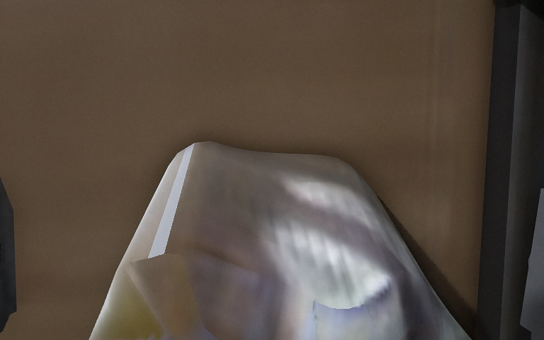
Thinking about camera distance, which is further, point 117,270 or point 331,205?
point 331,205

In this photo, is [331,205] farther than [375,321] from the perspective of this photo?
Yes

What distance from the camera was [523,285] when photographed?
10.7 centimetres

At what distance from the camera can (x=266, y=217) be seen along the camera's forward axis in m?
0.080

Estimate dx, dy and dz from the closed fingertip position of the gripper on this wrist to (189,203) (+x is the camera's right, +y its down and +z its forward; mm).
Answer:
(-12, -7, -4)

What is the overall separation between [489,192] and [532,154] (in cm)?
1.3

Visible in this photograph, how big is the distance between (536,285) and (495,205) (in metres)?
0.032

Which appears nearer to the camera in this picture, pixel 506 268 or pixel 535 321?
pixel 535 321

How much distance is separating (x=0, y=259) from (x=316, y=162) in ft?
0.197

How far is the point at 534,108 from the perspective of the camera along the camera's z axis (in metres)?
0.098

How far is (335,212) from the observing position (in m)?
0.087

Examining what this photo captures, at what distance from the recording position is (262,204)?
85mm

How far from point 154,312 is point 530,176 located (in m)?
0.078

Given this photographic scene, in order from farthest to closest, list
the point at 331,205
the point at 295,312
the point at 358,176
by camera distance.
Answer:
the point at 358,176
the point at 331,205
the point at 295,312

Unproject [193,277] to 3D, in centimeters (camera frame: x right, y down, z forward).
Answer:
(-0.9, 1.2, 6.0)

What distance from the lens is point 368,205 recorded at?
9.6 cm

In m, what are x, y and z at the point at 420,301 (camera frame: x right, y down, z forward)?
(0.022, 0.020, 0.079)

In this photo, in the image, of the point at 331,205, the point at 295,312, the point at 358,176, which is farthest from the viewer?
the point at 358,176

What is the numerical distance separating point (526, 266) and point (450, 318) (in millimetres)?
32

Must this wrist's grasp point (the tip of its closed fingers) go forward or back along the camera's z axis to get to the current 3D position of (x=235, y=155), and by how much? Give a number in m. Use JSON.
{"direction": "forward", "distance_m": 0.026}

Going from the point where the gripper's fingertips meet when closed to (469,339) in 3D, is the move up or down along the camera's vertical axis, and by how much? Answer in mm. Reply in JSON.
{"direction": "down", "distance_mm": 17}

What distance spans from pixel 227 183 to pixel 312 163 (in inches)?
0.96

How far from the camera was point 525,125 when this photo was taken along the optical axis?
0.325 ft

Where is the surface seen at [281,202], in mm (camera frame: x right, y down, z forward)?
(2, 5, 87)

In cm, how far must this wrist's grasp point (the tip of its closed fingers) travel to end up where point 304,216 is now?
0.7

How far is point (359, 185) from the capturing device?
0.104 metres

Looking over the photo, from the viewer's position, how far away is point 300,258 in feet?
0.233
